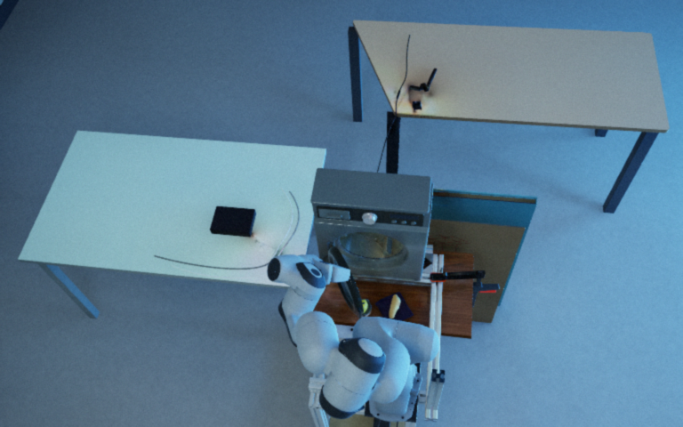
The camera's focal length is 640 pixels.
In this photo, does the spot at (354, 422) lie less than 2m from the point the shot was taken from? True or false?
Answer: False.
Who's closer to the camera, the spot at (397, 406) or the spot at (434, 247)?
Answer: spot at (397, 406)
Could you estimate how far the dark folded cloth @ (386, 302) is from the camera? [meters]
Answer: 2.38
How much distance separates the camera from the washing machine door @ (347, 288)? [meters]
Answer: 2.26
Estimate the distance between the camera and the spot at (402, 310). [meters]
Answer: 2.36
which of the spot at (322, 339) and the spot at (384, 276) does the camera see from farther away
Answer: spot at (384, 276)
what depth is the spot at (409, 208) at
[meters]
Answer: 2.03
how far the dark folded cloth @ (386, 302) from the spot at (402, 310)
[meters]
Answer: 0.07
